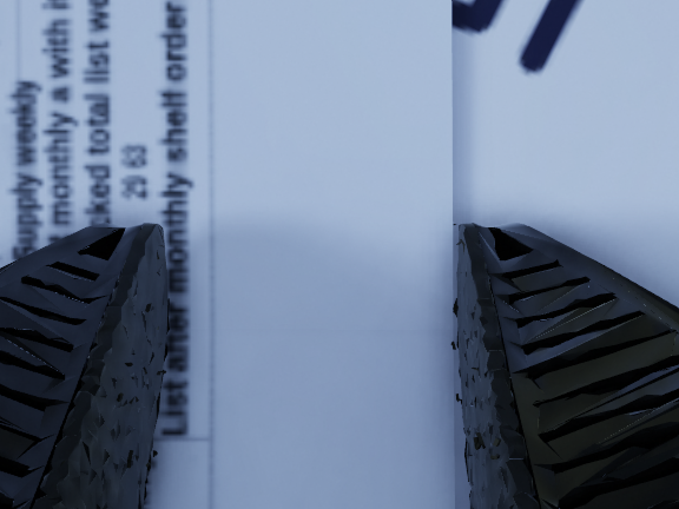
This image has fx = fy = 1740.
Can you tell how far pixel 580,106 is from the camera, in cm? 14.1 cm
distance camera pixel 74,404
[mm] 109 mm
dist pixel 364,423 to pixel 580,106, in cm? 3.1 cm
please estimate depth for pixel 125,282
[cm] 12.3 cm
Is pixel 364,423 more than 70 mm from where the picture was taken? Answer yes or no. Yes
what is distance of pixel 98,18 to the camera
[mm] 140 mm
